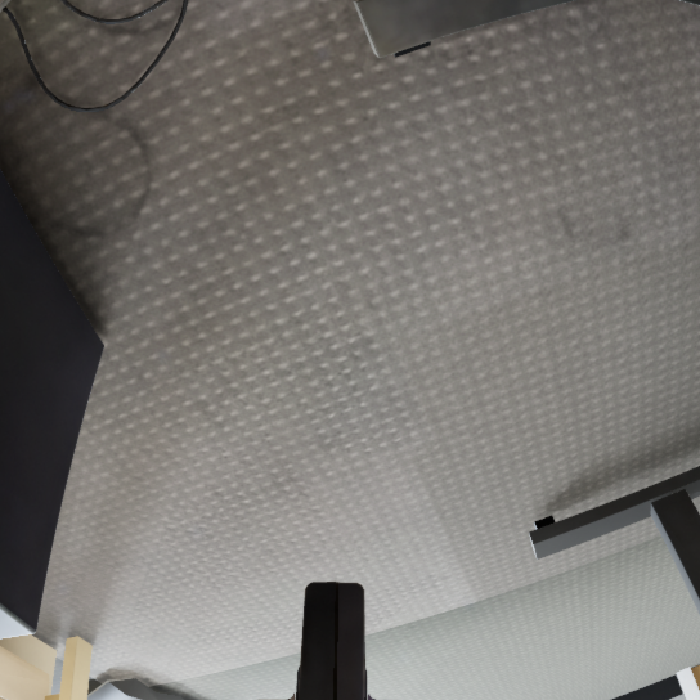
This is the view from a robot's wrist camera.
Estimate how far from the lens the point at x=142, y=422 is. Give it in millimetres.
939

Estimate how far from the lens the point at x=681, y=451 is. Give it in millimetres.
1160

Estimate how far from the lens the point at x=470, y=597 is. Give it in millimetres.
1409

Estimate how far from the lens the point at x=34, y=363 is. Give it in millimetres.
625

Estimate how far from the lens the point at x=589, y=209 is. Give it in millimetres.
802

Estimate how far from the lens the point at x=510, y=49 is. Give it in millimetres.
660

